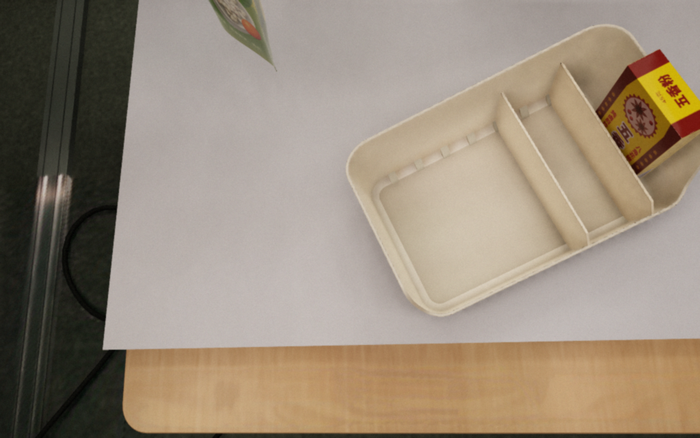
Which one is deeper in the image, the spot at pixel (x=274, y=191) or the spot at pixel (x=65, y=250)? spot at pixel (x=65, y=250)
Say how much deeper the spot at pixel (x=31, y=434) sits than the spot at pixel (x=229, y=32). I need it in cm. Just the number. 69.2
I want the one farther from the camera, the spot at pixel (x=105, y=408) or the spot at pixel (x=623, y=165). spot at pixel (x=105, y=408)
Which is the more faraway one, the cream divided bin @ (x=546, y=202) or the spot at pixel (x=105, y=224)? spot at pixel (x=105, y=224)
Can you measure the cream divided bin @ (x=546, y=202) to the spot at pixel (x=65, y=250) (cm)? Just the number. 112.0
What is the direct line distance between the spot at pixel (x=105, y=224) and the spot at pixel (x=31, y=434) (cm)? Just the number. 47.0
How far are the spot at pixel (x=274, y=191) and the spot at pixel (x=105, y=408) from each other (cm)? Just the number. 87.3
